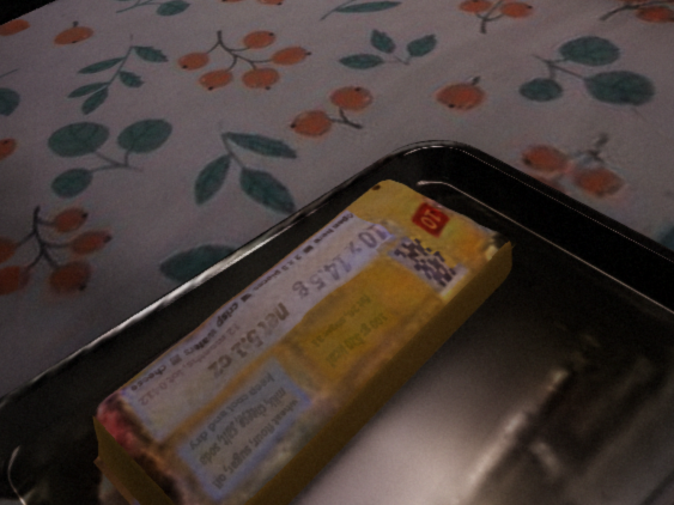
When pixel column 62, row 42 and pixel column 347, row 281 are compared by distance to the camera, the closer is pixel column 347, row 281.
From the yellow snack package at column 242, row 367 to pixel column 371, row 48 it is 11 inches.
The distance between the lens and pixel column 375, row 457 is 12 inches.
